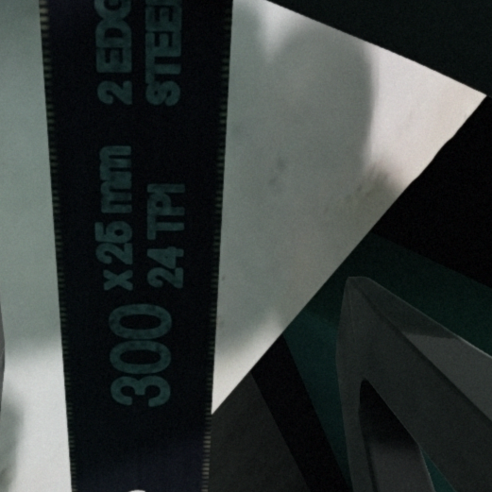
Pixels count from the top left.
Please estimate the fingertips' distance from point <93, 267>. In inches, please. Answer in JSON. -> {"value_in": 0.5}
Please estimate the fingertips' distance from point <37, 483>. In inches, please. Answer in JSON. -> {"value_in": 7.7}
